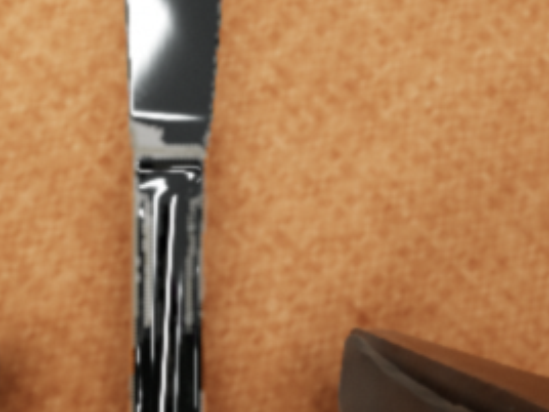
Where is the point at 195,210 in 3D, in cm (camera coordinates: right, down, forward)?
(-1.1, 0.1, 13.5)

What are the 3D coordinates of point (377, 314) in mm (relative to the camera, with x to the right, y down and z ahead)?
(15, 16, 143)

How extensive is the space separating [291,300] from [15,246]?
41 millimetres

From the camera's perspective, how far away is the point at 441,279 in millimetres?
145

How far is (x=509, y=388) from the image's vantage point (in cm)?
7.8

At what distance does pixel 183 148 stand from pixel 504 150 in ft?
0.162

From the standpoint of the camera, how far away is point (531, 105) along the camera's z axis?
0.150 metres

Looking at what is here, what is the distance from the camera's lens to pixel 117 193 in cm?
13.8

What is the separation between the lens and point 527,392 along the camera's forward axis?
3.02 inches

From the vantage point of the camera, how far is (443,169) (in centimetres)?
14.7

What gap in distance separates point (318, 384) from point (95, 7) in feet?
0.215

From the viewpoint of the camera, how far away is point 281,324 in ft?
0.460

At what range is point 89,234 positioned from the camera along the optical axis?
13.7 cm

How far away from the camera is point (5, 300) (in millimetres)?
133

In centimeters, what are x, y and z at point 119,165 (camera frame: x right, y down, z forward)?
(-2.3, -0.6, 13.9)
